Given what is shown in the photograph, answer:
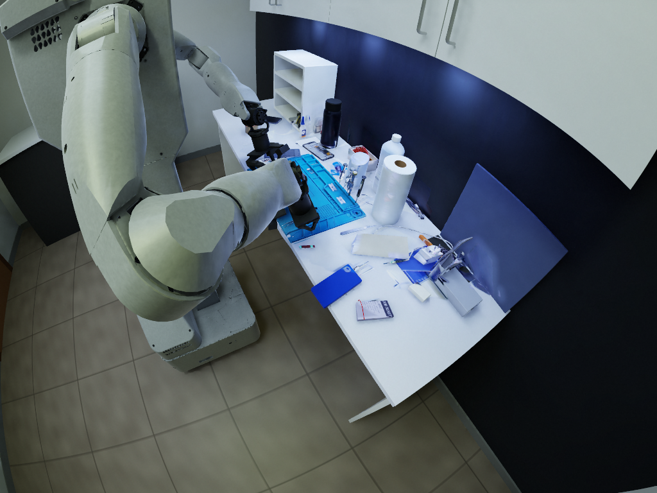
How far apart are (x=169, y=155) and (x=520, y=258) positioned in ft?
3.356

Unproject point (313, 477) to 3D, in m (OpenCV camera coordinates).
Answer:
(-0.069, 1.056, 0.995)

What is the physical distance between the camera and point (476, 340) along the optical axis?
73.3cm

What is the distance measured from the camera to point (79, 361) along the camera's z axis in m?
1.133

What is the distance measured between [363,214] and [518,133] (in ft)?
1.951

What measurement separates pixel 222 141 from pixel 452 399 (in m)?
2.054

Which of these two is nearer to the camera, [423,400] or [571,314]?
[571,314]

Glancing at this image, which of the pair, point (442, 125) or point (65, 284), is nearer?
point (442, 125)

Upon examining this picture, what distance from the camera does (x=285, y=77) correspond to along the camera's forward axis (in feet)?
4.269

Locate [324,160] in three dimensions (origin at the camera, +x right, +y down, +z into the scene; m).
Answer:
(-0.019, -0.381, 1.224)

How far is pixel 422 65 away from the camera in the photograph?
2.549ft

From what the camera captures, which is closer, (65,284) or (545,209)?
(545,209)

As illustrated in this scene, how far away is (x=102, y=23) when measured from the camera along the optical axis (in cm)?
24.0

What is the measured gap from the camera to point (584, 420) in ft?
1.809

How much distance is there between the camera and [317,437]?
3.701ft

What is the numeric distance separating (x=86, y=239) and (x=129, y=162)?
0.086 m

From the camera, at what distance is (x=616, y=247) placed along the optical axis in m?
0.432

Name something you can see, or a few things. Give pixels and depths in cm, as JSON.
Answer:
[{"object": "blue rectangular slab", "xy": [338, 289], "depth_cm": 80.0}, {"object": "grey power supply", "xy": [451, 285], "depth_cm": 80.9}, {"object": "job ticket packet", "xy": [382, 307], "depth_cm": 77.4}, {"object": "white charger", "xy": [432, 253], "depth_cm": 85.9}, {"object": "black thermos bottle", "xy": [328, 120], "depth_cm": 118.0}, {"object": "folded paper", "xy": [391, 243], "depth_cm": 88.0}]
